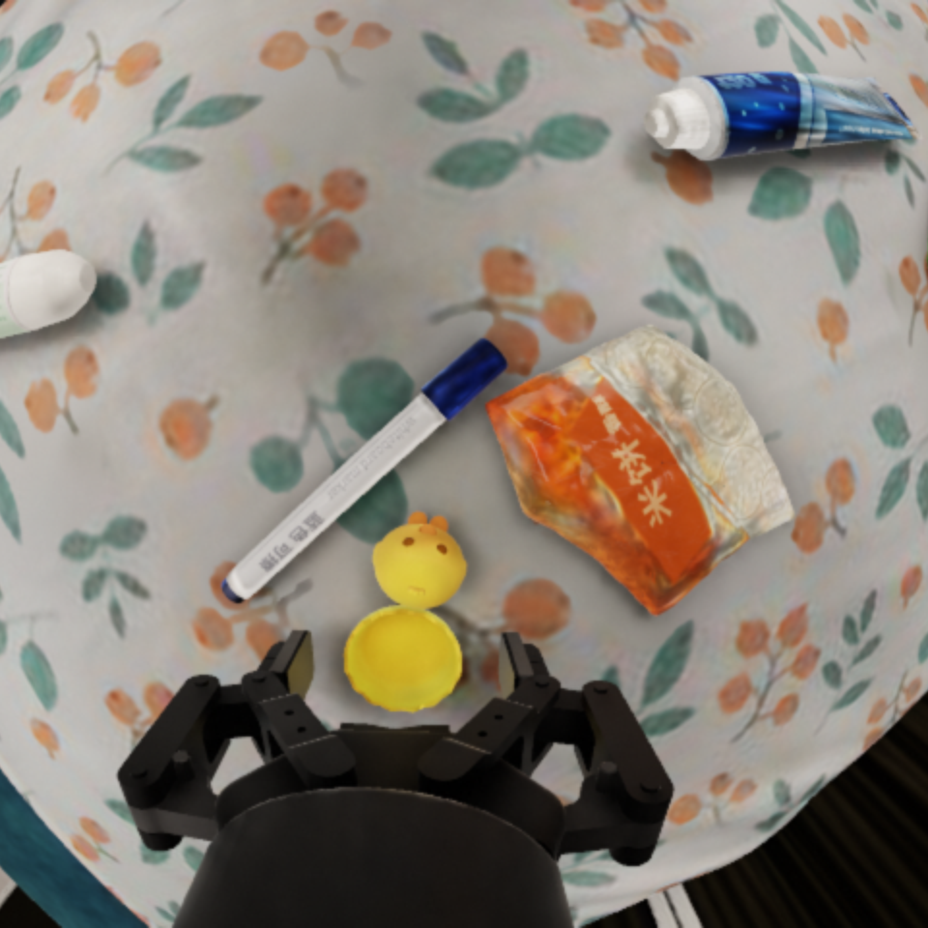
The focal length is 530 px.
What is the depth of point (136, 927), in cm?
26.0
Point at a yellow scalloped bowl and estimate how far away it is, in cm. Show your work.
Pixel: (408, 660)
Edge pixels: (344, 659), (461, 659)
Size in pixels = 461 - 344 = 117 px
Real size ≈ 4.8 cm
Distance = focal length × real size / size in pixels = 530 × 4.8 / 117 = 21.7 cm
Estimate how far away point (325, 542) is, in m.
0.214
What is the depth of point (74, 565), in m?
0.216
